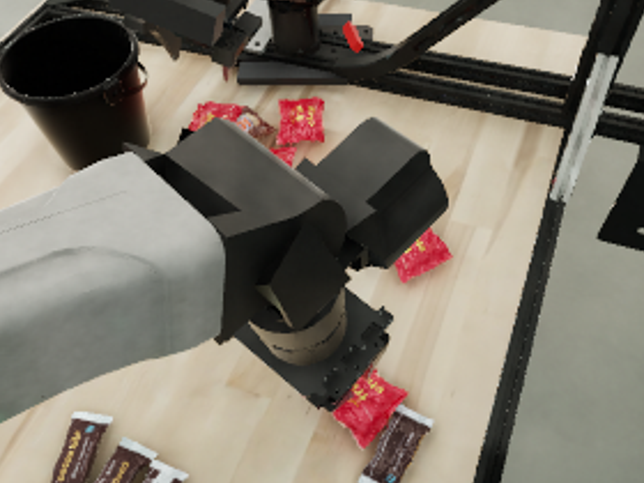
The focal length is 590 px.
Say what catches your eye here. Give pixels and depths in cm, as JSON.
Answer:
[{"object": "black bucket", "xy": [56, 56], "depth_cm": 69.9}]

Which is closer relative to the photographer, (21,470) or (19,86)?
(21,470)

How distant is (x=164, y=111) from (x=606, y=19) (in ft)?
1.634

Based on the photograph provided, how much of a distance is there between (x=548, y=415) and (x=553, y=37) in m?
0.912

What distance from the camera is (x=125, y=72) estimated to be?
61.9cm

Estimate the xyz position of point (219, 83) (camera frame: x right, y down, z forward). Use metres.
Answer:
(-0.134, -0.195, 0.789)

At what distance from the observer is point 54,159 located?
0.713 m

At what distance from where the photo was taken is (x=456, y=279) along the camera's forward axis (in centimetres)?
57.9

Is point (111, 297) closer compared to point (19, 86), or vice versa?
point (111, 297)

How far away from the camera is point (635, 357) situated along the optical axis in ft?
4.811

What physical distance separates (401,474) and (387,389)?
7.3 cm

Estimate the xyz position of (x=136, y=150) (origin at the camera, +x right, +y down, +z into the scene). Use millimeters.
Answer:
(-70, -32, 228)

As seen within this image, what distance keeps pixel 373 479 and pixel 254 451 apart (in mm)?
102

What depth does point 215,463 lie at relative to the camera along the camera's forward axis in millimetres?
470

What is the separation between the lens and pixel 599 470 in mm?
1291

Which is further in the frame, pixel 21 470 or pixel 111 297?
pixel 21 470

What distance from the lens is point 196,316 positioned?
8.29 inches

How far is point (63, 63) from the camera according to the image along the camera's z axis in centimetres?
70.7
